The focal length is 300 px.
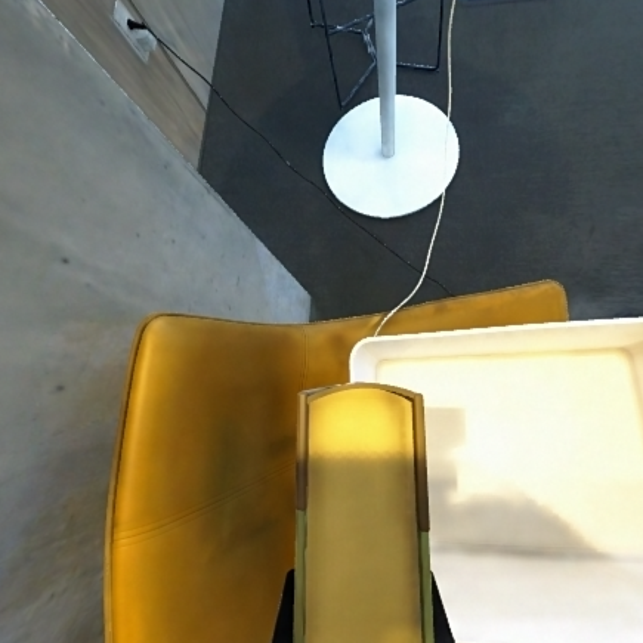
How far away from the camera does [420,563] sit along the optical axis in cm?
7.3

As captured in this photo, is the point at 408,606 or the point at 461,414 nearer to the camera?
the point at 408,606

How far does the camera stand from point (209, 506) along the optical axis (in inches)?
11.22

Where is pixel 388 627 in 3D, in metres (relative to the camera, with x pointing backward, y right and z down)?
(-0.072, 0.018, 0.080)

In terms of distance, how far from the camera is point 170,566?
24.3cm

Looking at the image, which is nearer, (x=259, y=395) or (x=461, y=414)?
(x=259, y=395)

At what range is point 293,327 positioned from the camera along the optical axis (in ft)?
1.53

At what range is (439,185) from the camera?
1245 mm

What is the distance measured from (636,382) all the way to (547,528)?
0.23 meters

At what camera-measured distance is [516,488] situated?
0.38 metres

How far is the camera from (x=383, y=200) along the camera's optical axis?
1292 millimetres

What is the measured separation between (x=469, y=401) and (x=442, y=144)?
1.27 m

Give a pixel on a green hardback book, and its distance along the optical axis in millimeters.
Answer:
(340,478), 82 millimeters

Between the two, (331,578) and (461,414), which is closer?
(331,578)

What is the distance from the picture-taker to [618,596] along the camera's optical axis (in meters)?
0.27

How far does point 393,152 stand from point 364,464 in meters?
1.48

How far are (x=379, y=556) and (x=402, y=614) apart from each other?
0.01 meters

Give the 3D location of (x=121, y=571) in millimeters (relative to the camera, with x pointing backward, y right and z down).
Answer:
(-226, -142, 184)
